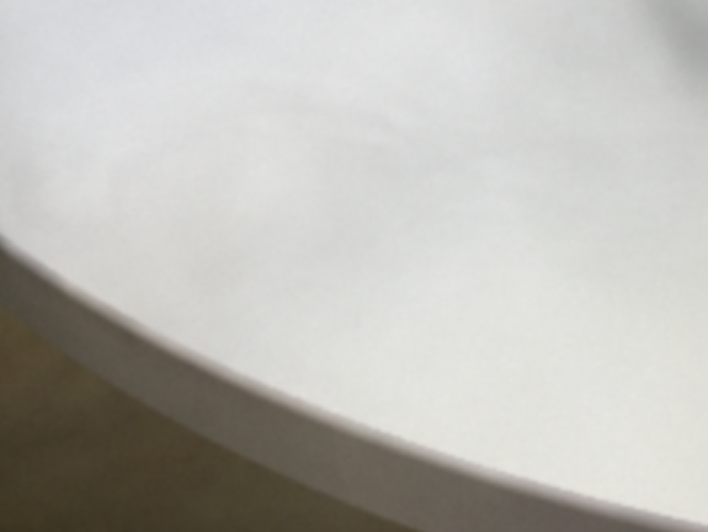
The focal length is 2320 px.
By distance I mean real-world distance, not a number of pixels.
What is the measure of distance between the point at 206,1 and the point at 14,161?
0.08 meters

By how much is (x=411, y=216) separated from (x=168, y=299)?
6.2cm

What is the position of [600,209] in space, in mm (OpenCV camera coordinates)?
(59, -14, 554)

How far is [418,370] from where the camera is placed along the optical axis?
20.34 inches

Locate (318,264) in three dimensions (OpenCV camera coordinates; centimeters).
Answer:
(-0.8, 0.0, 55.1)

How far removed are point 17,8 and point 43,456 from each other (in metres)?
0.98

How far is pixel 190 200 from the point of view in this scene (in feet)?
1.89

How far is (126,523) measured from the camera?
1.54m

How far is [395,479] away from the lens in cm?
50.5

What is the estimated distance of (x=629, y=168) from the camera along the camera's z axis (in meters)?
0.57

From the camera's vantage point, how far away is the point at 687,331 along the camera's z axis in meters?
0.52

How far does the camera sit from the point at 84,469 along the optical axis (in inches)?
62.65

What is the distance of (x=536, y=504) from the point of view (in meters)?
0.48

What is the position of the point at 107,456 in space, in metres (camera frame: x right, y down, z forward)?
(-0.168, 0.130, 1.599)

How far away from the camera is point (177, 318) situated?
1.774ft
